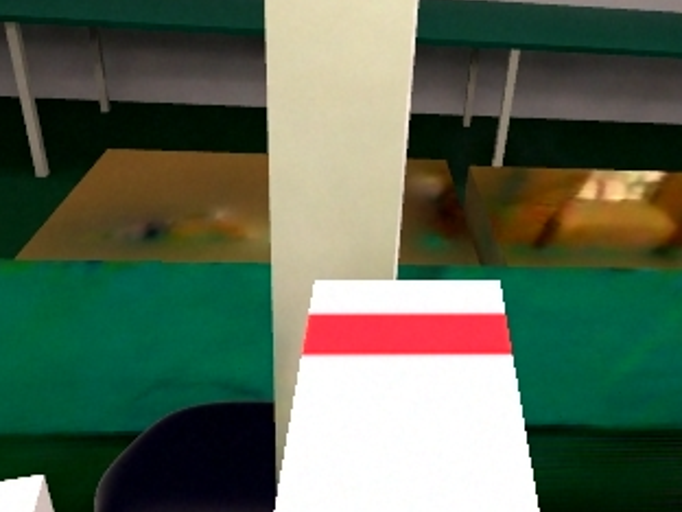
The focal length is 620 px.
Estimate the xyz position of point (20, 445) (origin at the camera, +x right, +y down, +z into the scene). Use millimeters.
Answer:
(-385, 222, 861)

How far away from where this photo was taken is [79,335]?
101.3 centimetres

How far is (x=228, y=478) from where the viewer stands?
2.242 feet

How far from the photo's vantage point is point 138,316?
1.050 meters

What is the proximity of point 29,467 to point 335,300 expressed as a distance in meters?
0.762

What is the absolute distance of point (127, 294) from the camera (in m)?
1.096

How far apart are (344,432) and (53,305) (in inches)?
39.69

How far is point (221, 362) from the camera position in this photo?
965 millimetres

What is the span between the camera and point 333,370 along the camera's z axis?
7.25 inches

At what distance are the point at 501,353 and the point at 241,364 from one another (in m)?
0.809

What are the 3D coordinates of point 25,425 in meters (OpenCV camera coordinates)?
(-0.388, 0.202, 0.876)

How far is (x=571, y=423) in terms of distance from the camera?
863mm

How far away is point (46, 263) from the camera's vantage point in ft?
3.825
